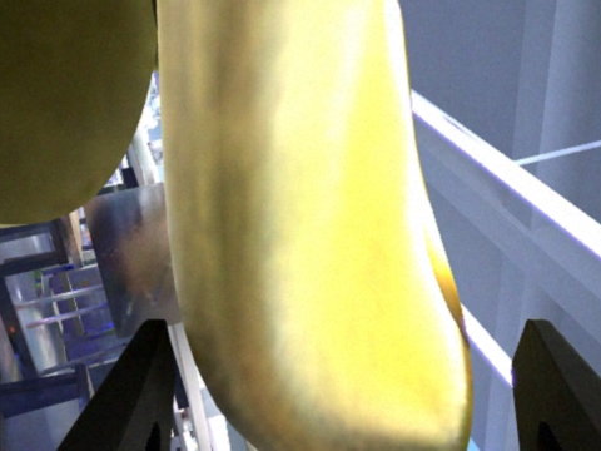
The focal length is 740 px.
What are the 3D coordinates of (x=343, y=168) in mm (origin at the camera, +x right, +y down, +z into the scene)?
(12, -15, 200)

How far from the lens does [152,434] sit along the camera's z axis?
109 millimetres

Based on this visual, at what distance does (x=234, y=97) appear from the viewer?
66 millimetres

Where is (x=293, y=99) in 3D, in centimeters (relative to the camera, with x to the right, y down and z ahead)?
(-0.1, -1.4, 8.0)

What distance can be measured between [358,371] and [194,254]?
9.8 centimetres

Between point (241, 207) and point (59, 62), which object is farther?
point (59, 62)

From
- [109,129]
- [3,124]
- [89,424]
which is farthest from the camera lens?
[109,129]

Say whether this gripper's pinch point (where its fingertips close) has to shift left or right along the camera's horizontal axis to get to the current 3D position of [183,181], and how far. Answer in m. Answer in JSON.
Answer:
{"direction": "left", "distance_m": 0.018}

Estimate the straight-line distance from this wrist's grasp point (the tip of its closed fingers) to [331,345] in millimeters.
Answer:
36

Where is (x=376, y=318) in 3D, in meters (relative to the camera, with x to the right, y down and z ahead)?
(0.021, 0.025, 0.199)

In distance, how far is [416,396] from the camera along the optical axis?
0.618 feet

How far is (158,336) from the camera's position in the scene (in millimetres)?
108

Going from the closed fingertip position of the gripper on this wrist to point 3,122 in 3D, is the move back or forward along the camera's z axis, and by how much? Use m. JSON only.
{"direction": "forward", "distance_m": 0.040}

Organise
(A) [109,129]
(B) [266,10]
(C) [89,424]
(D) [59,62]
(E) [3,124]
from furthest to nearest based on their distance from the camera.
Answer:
(A) [109,129]
(D) [59,62]
(E) [3,124]
(C) [89,424]
(B) [266,10]

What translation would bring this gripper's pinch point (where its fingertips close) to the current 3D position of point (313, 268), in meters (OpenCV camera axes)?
(-0.005, -0.011, 0.017)

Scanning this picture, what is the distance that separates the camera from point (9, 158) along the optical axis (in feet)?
0.52

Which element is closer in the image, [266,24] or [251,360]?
[266,24]

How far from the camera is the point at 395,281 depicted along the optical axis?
223 mm

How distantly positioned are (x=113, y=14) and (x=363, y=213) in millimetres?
105

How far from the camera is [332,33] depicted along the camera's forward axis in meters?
0.09

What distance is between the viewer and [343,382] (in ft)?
0.51

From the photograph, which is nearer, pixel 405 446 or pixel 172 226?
pixel 172 226

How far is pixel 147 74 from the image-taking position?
276 mm

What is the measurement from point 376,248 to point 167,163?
157 mm

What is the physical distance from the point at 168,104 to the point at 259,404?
0.06 meters

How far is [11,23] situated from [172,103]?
0.401 feet

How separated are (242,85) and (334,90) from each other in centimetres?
4.3
